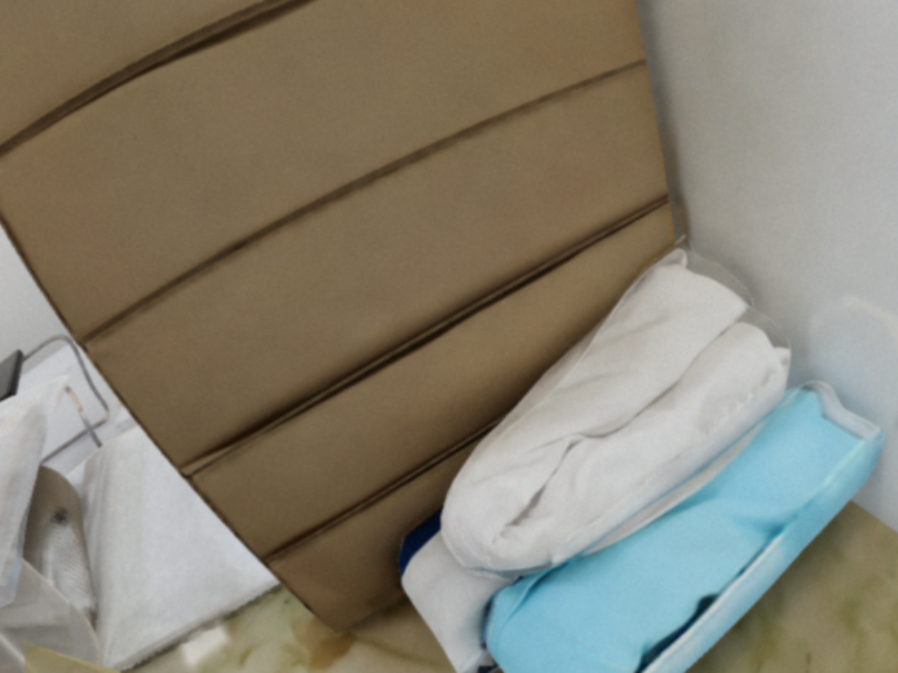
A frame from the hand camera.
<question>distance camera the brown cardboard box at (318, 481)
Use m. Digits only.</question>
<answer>0.296</answer>
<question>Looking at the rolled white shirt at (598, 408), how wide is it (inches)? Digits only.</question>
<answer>3.7</answer>
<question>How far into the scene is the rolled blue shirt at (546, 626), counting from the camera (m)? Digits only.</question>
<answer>0.275</answer>
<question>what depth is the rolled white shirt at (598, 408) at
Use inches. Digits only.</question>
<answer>12.3</answer>
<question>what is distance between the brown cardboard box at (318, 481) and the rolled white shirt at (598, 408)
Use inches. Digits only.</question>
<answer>6.0</answer>
